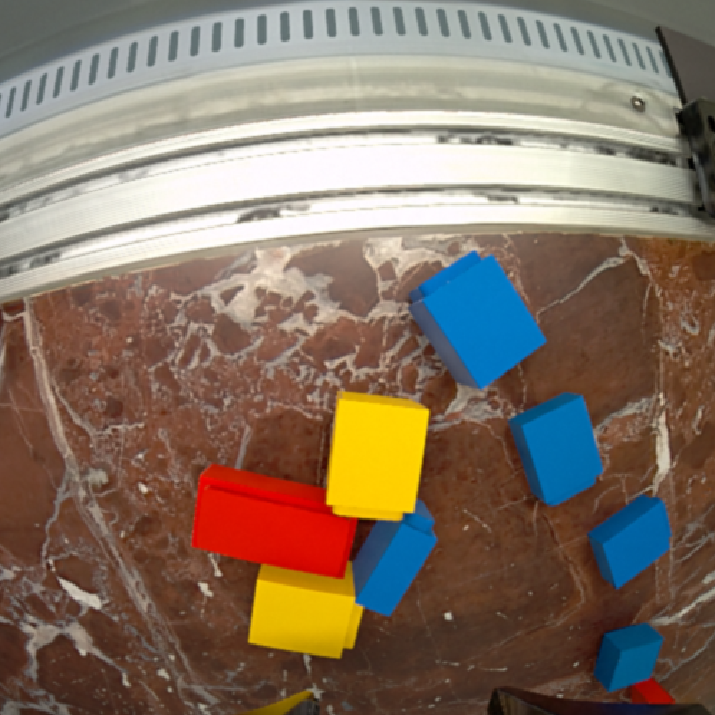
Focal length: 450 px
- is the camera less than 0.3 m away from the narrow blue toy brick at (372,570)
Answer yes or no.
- Yes
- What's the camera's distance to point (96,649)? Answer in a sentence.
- It's roughly 0.179 m from the lens.
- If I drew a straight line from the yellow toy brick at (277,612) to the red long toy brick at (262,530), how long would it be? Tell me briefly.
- Roughly 0.034 m.
